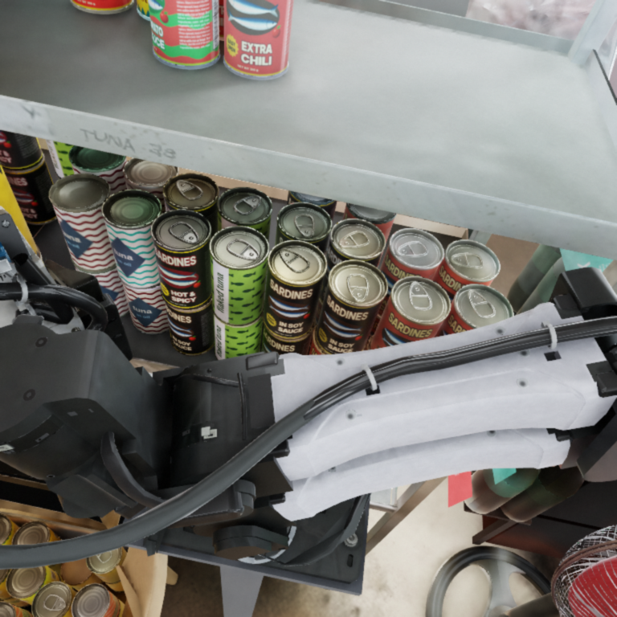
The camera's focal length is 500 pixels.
Along the camera's viewing axis, the black sardine can at x=360, y=299 is 430 mm out.
The spot at x=222, y=71 and the black sardine can at x=360, y=299 are 217 mm apart.
Seen from the camera, the spot at x=222, y=71 lies at a depth of 398 mm.
The camera is separated from the lime tuna can at x=242, y=277 by 441 mm.
Of the white teal tuna can at x=136, y=262 and the spot at x=177, y=369, the lower depth value goes to the spot at x=177, y=369.
As far as I can tell, the spot at x=189, y=91 is 374 mm from the camera.
